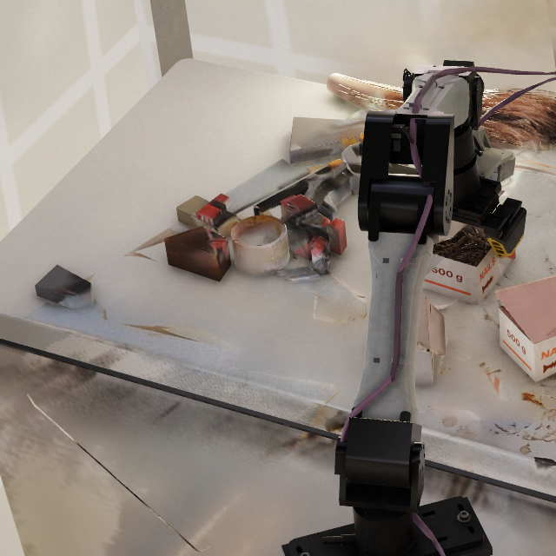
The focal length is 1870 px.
> Tell me how far into the scene the dark reddish-brown block at (195, 245) sits, measured from the camera.
2.38 metres.
> How much distance lies between the small dark grey block at (47, 288) and the black red hardware at (318, 237), point to point?
0.35 metres.
> Report the depth value at the small dark grey block at (47, 288).
2.38 metres.
